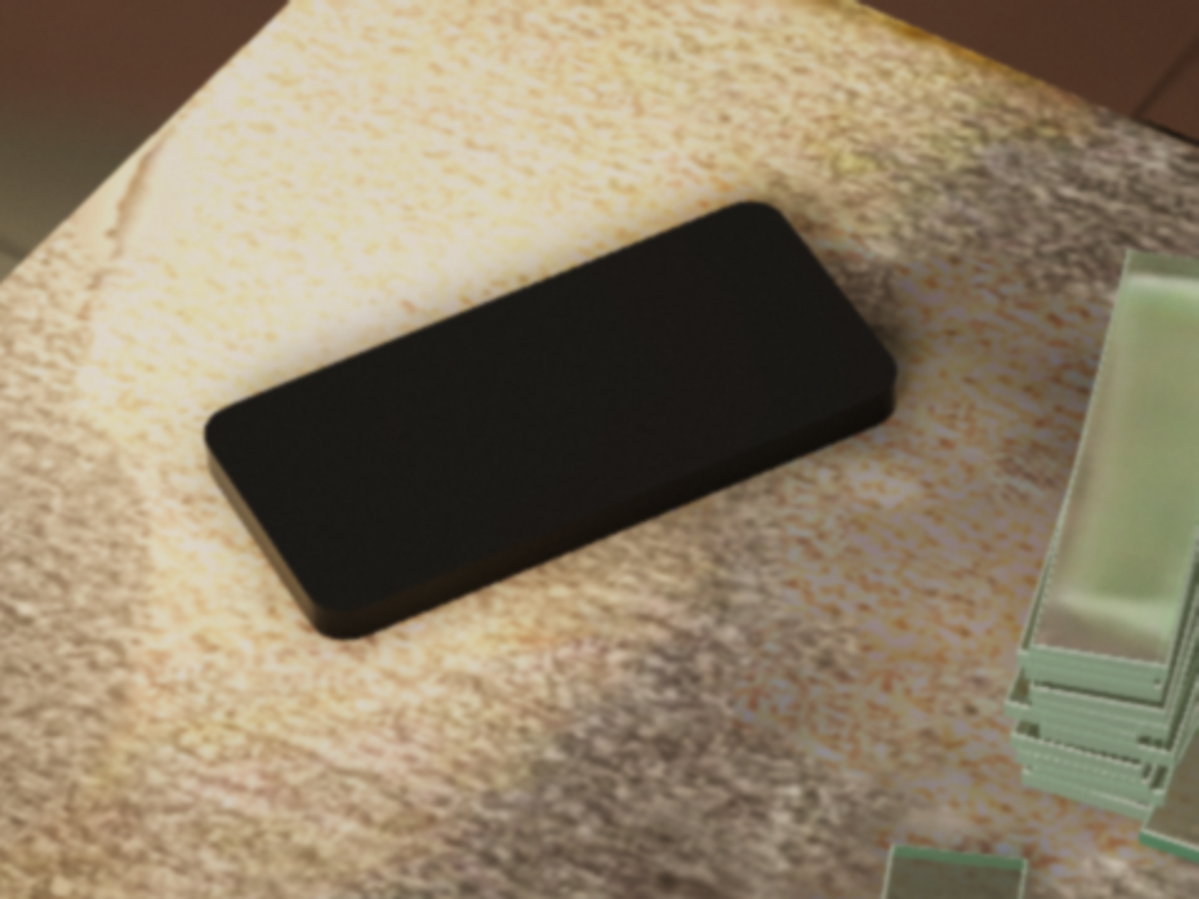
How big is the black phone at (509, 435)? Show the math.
True size ≈ 15.4 cm
Opposite edges: (252, 538), (848, 300)
Size in the image = √((848 - 252)² + (538 - 300)²) = 642 px
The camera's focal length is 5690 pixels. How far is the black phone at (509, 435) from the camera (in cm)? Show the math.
Distance = focal length · true size / size in the image = 5690 · 15.4 / 642 = 136.5 cm
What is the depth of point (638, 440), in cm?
130.9
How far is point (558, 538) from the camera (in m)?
1.29
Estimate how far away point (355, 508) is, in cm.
130.0
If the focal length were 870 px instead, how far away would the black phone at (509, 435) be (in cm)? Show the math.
Distance = focal length · true size / size in the image = 870 · 15.4 / 642 = 20.9 cm
